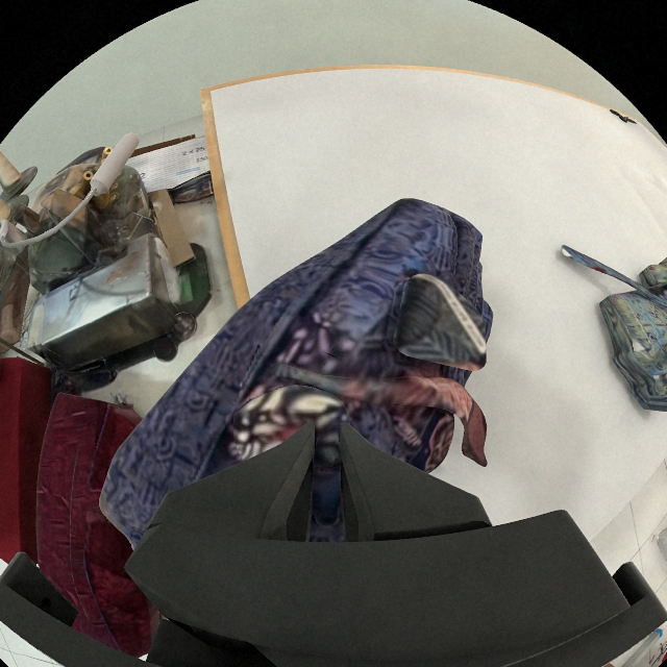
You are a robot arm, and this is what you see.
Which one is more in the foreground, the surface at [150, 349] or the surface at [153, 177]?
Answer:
the surface at [150, 349]
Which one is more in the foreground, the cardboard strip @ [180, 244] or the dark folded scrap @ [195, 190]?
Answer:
the cardboard strip
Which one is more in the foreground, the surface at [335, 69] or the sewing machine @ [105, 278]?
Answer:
the sewing machine @ [105, 278]
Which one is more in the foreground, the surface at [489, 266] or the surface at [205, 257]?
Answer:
the surface at [489, 266]
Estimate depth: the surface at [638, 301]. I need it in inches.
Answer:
roughly 10.8in
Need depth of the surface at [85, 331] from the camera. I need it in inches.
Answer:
roughly 11.7in
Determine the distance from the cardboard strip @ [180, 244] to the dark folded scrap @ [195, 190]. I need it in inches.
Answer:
roughly 5.6in
